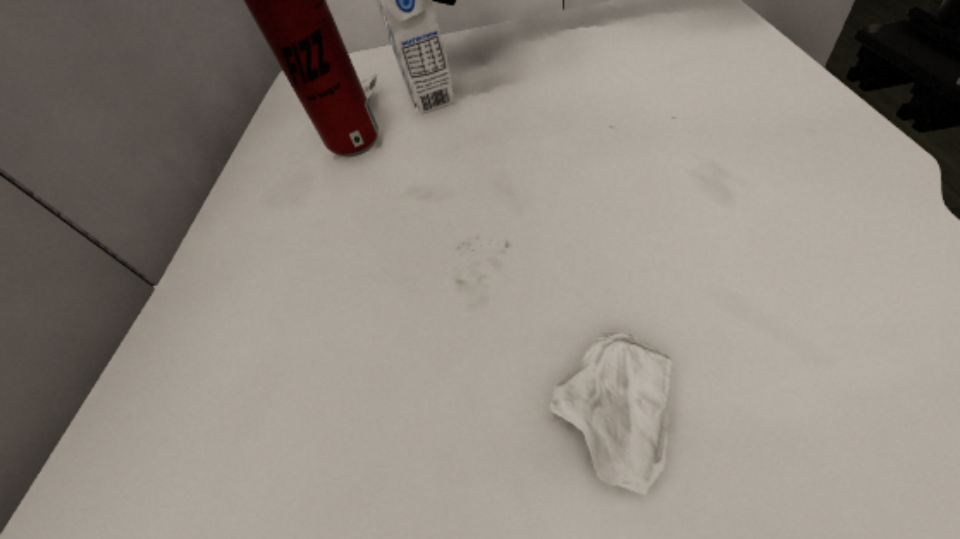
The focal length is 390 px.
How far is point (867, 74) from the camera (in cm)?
35.5
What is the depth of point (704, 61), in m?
0.392
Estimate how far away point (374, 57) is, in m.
0.531
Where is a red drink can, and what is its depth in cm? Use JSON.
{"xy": [284, 7], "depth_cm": 28.6}
